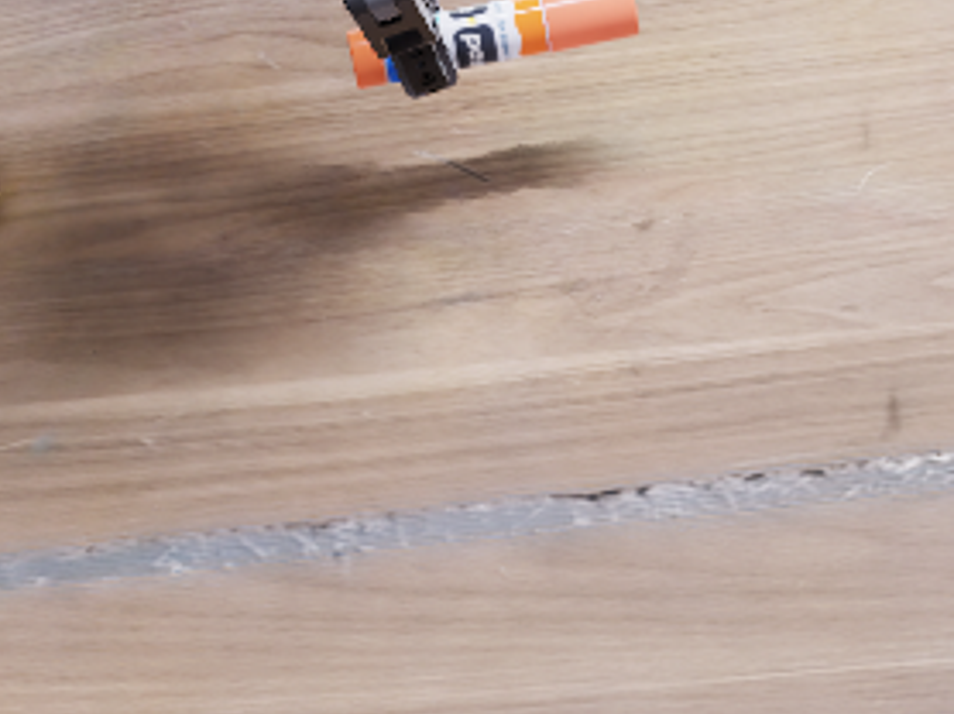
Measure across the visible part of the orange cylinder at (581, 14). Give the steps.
Actual size ~ 3.5 cm
Edge pixels: (546, 21), (634, 4)
Apparent size = sqrt((634 - 546)**2 + (21 - 4)**2) = 90 px
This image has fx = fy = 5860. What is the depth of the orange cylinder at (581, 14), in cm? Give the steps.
Depth = focal length * actual size / apparent size = 5860 * 3.5 / 90 = 227.9 cm
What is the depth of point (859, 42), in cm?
237.9
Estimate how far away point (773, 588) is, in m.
2.175
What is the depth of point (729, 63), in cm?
238.6
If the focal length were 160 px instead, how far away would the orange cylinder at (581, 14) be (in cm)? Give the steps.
Depth = focal length * actual size / apparent size = 160 * 3.5 / 90 = 6.2 cm
